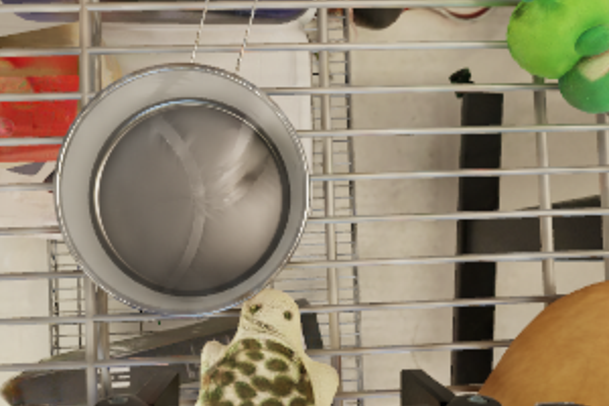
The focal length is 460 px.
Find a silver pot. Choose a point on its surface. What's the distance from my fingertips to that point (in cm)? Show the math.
Where the fingertips would meet: at (288, 390), depth: about 17.3 cm
Silver pot: at (151, 212), depth: about 20.3 cm
Ahead = object depth - fingertip depth = 20.3 - 17.3 = 3.0 cm
Right of the fingertips: about -5.9 cm
Down from the fingertips: about -6.9 cm
Distance = sqrt(ahead^2 + right^2 + down^2) = sqrt(3.0^2 + (-5.9)^2 + (-6.9)^2) = 9.6 cm
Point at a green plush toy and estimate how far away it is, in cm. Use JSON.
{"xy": [569, 23], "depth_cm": 18.6}
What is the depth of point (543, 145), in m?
0.219
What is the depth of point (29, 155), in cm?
42.4
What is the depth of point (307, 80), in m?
0.628
